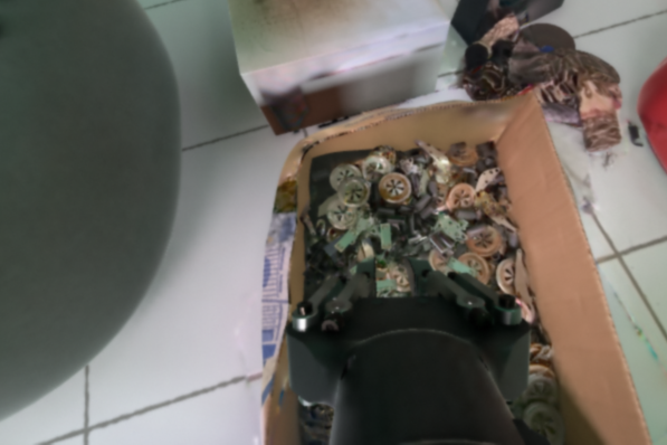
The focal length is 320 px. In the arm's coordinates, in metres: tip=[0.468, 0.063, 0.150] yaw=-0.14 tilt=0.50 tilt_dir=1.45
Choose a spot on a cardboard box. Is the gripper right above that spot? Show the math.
Cardboard box: at (535, 188)
Spot straight below the gripper: (387, 279)
Error right in the image ≈ 0.148 m
Error up in the image ≈ 0.075 m
Image right, in the arm's axes = (cos(yaw), sin(yaw)) = (cos(-0.14), sin(-0.14)) = (0.990, -0.140)
Image up, in the arm's axes = (-sin(yaw), cos(yaw)) = (0.140, 0.990)
Move = error right * image right + error up * image up = 0.148 * (0.990, -0.140) + 0.075 * (0.140, 0.990) = (0.157, 0.054) m
Goal = tip + move = (0.468, 0.063) + (0.157, 0.054) = (0.625, 0.117) m
Length of the move = sqrt(0.157^2 + 0.054^2) = 0.166 m
Lined up (within 0.02 m)? 0.166 >= 0.02, so no
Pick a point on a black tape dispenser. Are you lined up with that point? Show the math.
Black tape dispenser: at (529, 5)
Spot straight below the gripper: (387, 279)
Error right in the image ≈ 0.221 m
Error up in the image ≈ 0.375 m
Image right, in the arm's axes = (cos(yaw), sin(yaw)) = (cos(-0.14), sin(-0.14)) = (0.990, -0.140)
Image up, in the arm's axes = (-sin(yaw), cos(yaw)) = (0.140, 0.990)
Move = error right * image right + error up * image up = 0.221 * (0.990, -0.140) + 0.375 * (0.140, 0.990) = (0.271, 0.340) m
Goal = tip + move = (0.468, 0.063) + (0.271, 0.340) = (0.739, 0.403) m
Length of the move = sqrt(0.271^2 + 0.340^2) = 0.435 m
Lined up (within 0.02 m)? 0.435 >= 0.02, so no
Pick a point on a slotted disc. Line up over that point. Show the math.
Slotted disc: at (552, 412)
Spot straight below the gripper: (387, 279)
Error right in the image ≈ 0.140 m
Error up in the image ≈ -0.123 m
Image right, in the arm's axes = (cos(yaw), sin(yaw)) = (cos(-0.14), sin(-0.14)) = (0.990, -0.140)
Image up, in the arm's axes = (-sin(yaw), cos(yaw)) = (0.140, 0.990)
Move = error right * image right + error up * image up = 0.140 * (0.990, -0.140) + (-0.123) * (0.140, 0.990) = (0.121, -0.141) m
Goal = tip + move = (0.468, 0.063) + (0.121, -0.141) = (0.589, -0.078) m
Length of the move = sqrt(0.121^2 + (-0.141)^2) = 0.186 m
Lined up already (within 0.02 m)? 0.186 >= 0.02, so no
